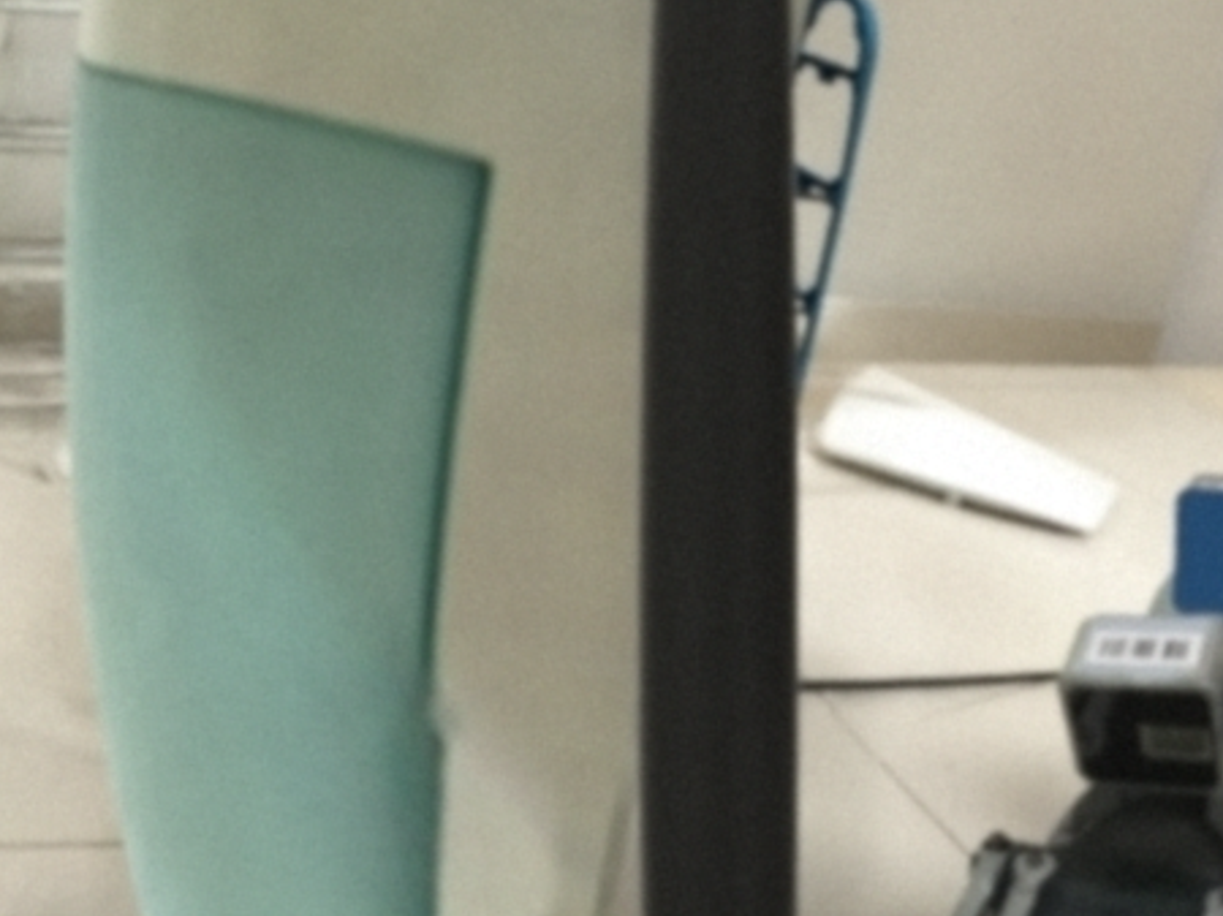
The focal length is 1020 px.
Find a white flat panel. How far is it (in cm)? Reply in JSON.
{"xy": [903, 430], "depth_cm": 141.0}
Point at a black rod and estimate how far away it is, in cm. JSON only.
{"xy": [694, 311], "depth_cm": 6.3}
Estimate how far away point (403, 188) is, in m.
0.194
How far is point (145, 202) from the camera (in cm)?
21.9
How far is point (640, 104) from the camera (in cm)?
17.6
